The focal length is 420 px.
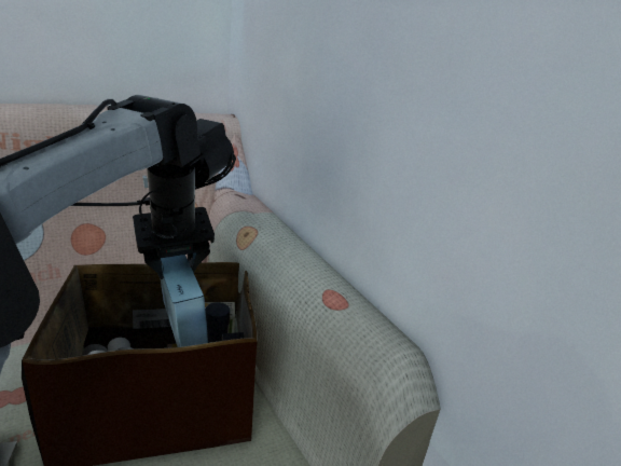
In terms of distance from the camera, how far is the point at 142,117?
430mm

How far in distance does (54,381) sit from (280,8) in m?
0.699

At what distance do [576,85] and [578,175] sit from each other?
7.1 cm

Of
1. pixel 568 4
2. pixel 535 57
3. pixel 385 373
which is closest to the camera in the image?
pixel 568 4

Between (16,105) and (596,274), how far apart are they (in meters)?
0.974

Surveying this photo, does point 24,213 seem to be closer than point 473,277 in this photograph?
Yes

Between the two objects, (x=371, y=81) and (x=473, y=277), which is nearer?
(x=473, y=277)

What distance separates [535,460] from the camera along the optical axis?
403 millimetres

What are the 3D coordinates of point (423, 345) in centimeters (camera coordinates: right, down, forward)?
(13.8, 13.9, 52.3)

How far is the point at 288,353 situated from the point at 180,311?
189 mm

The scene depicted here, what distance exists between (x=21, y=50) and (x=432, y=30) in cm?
82.0

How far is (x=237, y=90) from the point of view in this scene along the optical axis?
3.295ft

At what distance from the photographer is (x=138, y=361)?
1.788ft

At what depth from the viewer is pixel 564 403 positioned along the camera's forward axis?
37.3cm

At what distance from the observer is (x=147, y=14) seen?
915 mm

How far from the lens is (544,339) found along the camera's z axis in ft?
1.257

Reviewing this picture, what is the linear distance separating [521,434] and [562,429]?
4.6cm

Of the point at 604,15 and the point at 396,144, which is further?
the point at 396,144

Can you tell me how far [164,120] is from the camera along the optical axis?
0.448 m

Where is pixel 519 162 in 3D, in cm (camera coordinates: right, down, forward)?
(19.0, -6.4, 38.9)

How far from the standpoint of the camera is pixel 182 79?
3.289ft

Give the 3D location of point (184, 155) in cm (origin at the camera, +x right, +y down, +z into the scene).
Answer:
(-14.5, -8.9, 48.4)

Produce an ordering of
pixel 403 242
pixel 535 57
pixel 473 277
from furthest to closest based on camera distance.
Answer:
1. pixel 403 242
2. pixel 473 277
3. pixel 535 57
